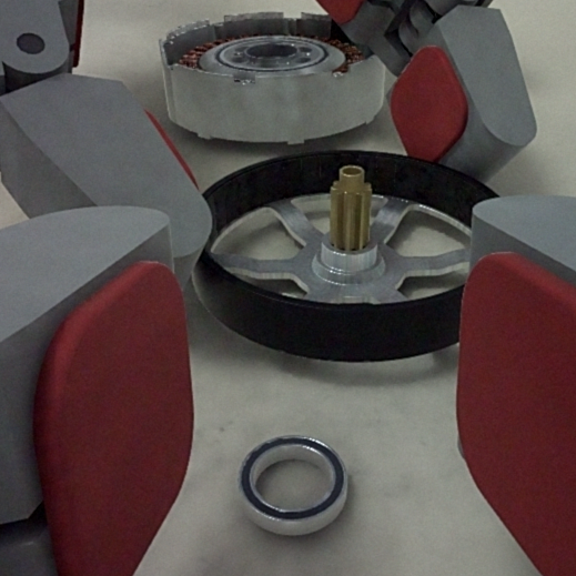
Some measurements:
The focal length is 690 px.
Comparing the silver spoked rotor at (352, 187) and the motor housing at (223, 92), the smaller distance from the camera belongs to the silver spoked rotor.
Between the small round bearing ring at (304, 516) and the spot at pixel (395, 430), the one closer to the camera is the small round bearing ring at (304, 516).
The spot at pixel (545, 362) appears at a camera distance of 2.6 inches.
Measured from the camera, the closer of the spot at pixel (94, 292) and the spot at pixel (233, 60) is the spot at pixel (94, 292).
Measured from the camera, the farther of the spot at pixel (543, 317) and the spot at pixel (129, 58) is the spot at pixel (129, 58).
